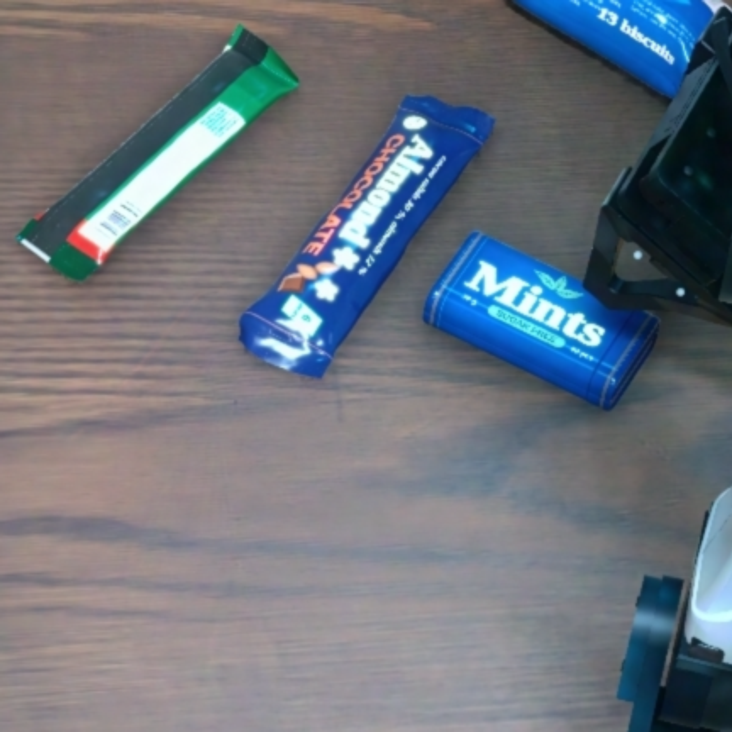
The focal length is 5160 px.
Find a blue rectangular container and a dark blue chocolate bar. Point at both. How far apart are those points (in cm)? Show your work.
Blue rectangular container: pixel (490, 273), depth ≈ 193.3 cm
Dark blue chocolate bar: pixel (415, 153), depth ≈ 197.1 cm
Difference across the image ≈ 5.5 cm
Depth difference = 197.1 - 193.3 = 3.8 cm
Total distance = sqrt(difference across the image^2 + depth difference^2) = sqrt(5.5^2 + 3.8^2) = 6.7 cm
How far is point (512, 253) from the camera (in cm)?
194.1
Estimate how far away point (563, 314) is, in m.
1.926
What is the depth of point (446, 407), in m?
1.919
